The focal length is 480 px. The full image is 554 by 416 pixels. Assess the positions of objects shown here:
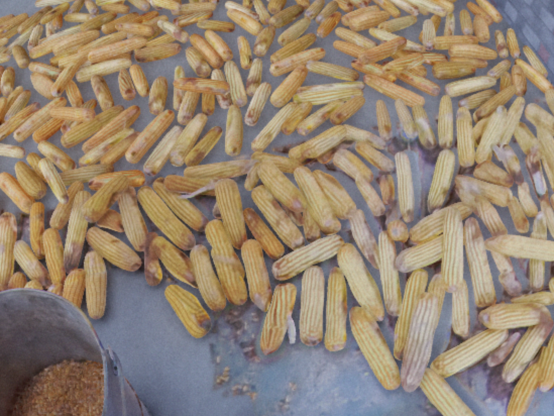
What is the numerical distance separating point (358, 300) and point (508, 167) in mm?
588

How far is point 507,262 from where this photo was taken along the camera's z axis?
1.013 m

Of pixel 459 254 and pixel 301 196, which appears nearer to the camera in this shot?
pixel 459 254

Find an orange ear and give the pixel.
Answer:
[52, 236]

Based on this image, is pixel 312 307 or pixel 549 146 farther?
pixel 549 146

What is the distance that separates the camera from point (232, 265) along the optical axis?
40.05 inches

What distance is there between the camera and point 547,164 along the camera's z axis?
120.7 cm

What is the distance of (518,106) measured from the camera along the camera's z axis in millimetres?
1295

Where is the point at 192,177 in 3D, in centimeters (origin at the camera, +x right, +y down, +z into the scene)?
(-20.4, -7.6, 115.7)

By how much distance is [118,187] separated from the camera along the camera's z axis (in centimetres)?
110.6

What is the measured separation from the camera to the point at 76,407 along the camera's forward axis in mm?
729

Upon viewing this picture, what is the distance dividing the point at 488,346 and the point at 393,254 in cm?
28.7

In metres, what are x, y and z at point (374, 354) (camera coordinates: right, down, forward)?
(0.191, 0.280, 0.887)

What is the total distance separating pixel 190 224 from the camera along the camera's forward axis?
3.601 ft

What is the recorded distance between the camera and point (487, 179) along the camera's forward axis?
3.894 ft

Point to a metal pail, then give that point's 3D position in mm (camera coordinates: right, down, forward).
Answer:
(24, 335), at (-419, 201, 704)

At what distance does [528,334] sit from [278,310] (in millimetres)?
540

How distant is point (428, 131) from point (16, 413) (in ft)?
3.898

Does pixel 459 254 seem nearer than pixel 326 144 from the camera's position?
Yes
